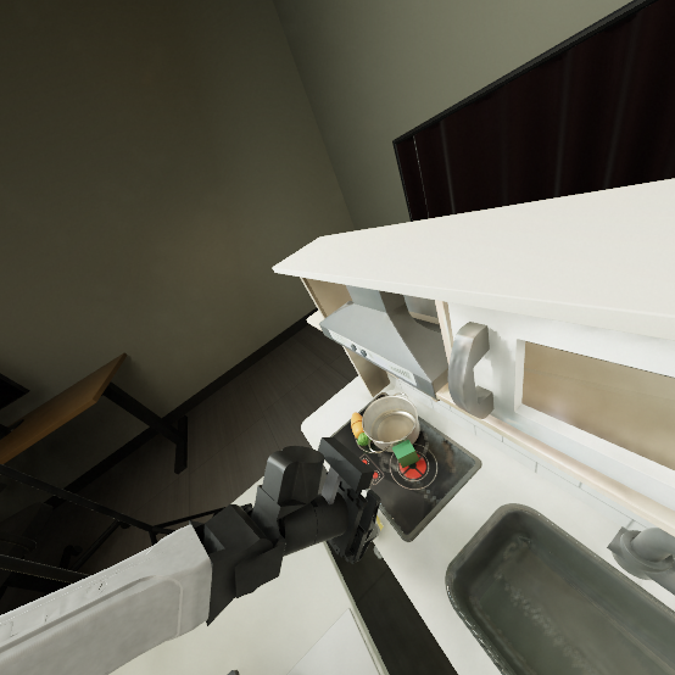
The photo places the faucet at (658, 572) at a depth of 24.0 centimeters.
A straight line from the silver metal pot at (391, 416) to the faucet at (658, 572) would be 38.9 centimeters long.
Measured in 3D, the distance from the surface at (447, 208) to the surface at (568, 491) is 106.0 centimeters.
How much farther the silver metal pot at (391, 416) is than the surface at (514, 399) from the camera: 38.3 centimeters.
